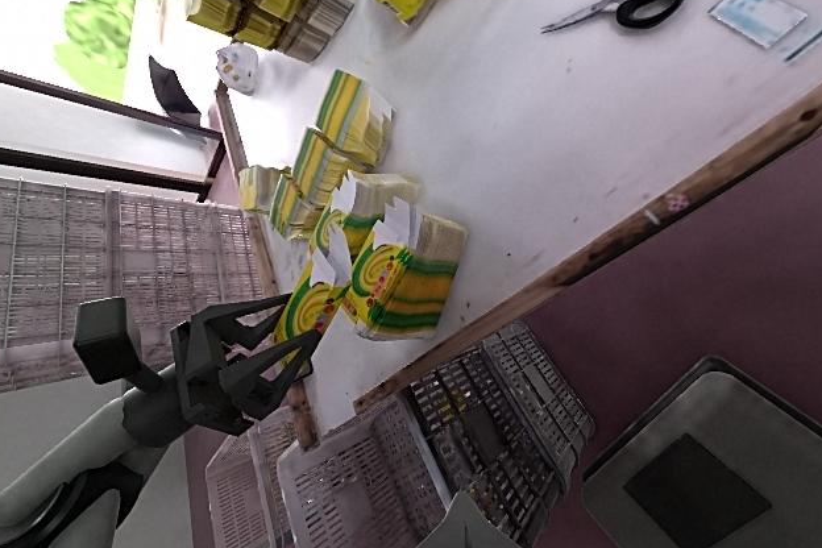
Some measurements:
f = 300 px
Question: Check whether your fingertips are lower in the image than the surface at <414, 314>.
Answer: Yes

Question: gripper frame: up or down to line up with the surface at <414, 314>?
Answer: Up

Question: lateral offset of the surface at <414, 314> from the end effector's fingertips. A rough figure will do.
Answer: 5cm left

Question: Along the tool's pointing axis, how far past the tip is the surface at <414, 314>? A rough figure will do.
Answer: Approx. 27cm

